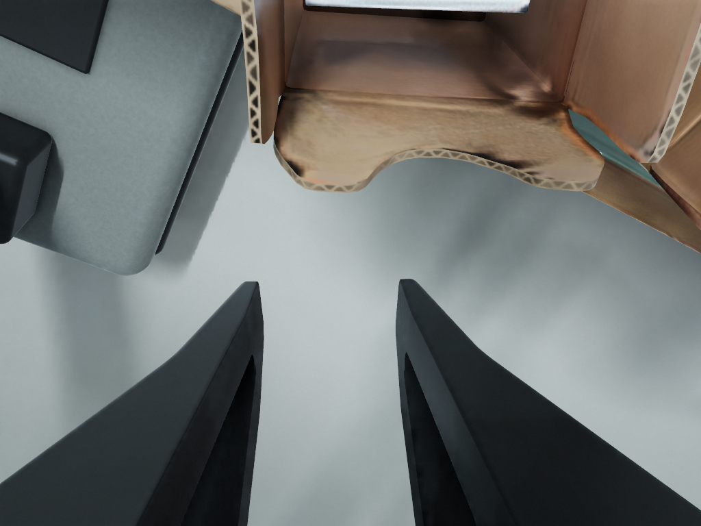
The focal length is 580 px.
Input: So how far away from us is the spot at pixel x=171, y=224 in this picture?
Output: 0.905 m.
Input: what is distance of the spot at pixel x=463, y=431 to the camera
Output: 0.067 m.
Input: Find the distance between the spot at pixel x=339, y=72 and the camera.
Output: 0.227 m.
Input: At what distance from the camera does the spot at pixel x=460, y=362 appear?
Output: 0.079 m.
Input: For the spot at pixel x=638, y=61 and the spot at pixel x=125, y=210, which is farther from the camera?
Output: The spot at pixel x=125, y=210.
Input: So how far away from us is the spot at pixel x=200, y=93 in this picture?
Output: 0.698 m.
